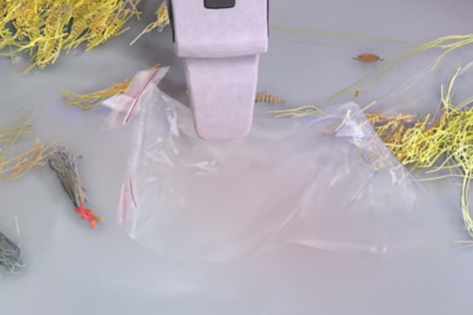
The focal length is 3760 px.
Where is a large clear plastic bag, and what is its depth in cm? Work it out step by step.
Location: (270, 180)
Edges: (127, 156), (428, 196)
Span in the image = sqrt((428 - 127)**2 + (196 - 156)**2) = 304 px
True span ~ 21.3 cm
Distance from the camera = focal length * true span / span in the image = 3760 * 21.3 / 304 = 263.4 cm
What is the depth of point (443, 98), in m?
2.715
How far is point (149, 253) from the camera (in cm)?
263.5
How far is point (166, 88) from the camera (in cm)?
273.1
